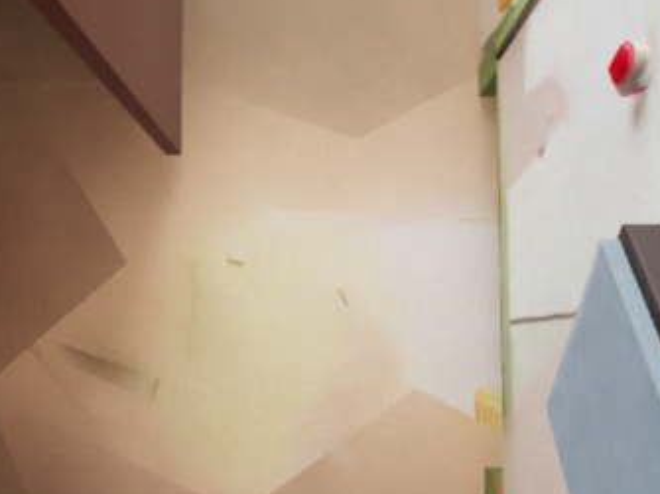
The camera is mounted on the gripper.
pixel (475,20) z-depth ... 114.7 cm.
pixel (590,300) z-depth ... 9.2 cm.
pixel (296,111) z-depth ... 113.2 cm.
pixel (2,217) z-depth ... 111.4 cm.
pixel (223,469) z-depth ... 108.8 cm.
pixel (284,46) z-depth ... 114.0 cm.
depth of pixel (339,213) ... 112.1 cm.
